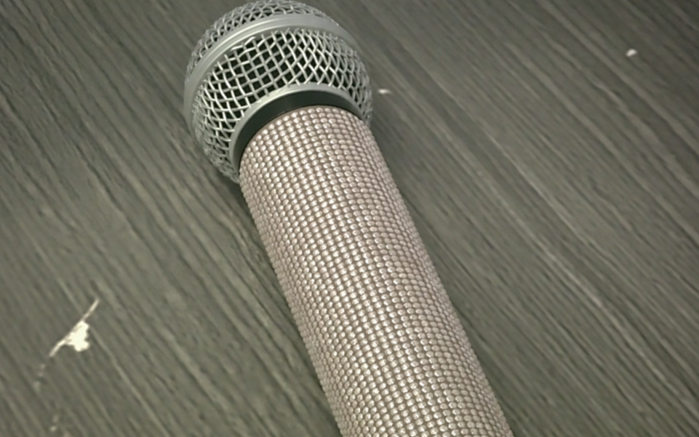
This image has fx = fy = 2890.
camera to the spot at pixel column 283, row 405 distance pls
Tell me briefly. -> 74.3 centimetres from the camera.
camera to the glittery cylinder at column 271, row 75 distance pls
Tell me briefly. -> 77.2 centimetres from the camera.
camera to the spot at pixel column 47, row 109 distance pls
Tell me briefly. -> 84.6 centimetres from the camera.
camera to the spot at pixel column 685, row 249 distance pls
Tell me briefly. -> 77.6 centimetres from the camera.
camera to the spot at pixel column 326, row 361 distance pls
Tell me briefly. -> 71.2 centimetres from the camera.
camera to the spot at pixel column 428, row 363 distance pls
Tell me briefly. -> 69.2 centimetres from the camera.
